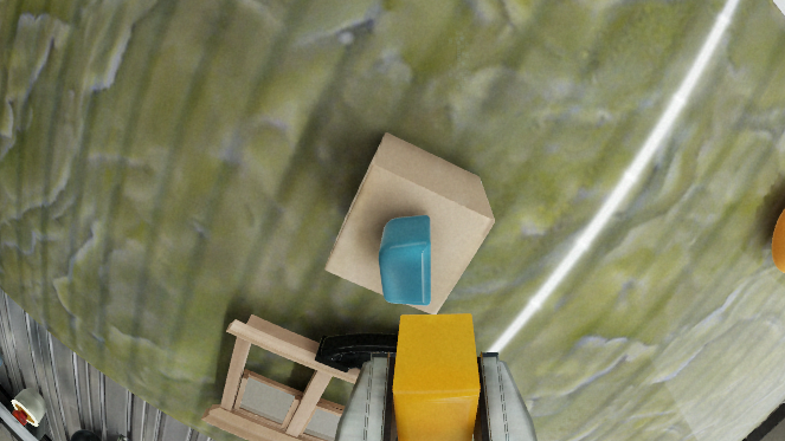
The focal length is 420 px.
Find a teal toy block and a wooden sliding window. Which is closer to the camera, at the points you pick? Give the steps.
Teal toy block: pixel (403, 258), depth ≈ 15.9 cm
Wooden sliding window: pixel (307, 439), depth ≈ 30.6 cm
Compare the depths: 15.9 < 30.6
Answer: teal toy block
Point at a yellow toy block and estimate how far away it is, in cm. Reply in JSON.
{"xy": [428, 430], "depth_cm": 8.8}
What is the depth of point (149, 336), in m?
0.291
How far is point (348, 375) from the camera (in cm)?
25.8
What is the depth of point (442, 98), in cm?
22.9
